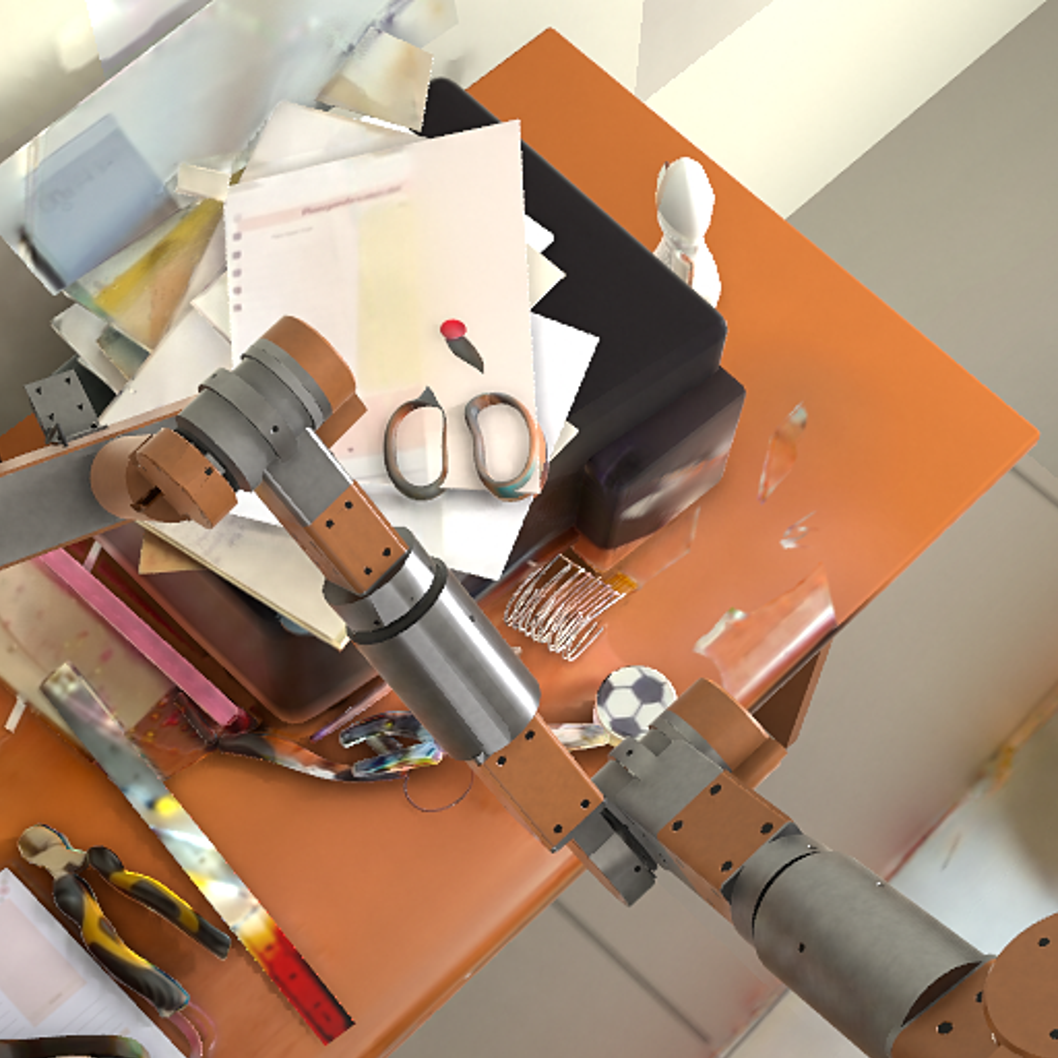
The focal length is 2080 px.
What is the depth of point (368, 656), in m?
0.970
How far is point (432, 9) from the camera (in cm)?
143.1
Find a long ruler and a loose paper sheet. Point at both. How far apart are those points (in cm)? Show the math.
Long ruler: pixel (313, 988), depth ≈ 136.0 cm
Loose paper sheet: pixel (319, 251), depth ≈ 132.1 cm
Offset across the image ≈ 47.7 cm
Depth offset = 136.0 - 132.1 = 3.9 cm
Distance = sqrt(offset across the image^2 + depth offset^2) = sqrt(47.7^2 + 3.9^2) = 47.9 cm
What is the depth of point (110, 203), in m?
1.323
